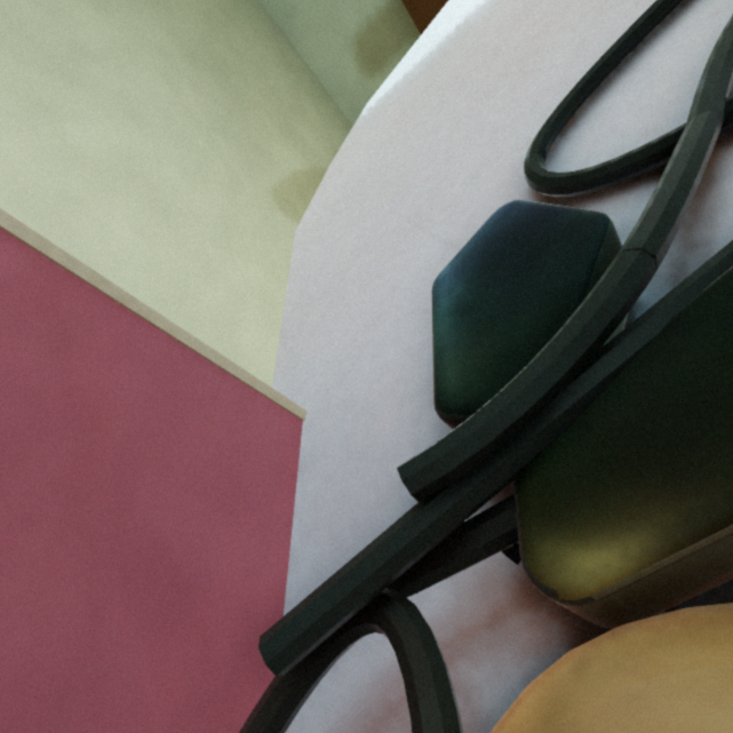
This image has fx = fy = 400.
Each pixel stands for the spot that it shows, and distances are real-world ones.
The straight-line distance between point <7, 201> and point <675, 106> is 53.4 inches.
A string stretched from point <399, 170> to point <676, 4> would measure 3.3 inches.
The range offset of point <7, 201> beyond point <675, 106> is 35.9 inches.
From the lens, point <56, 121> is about 45.7 inches away.
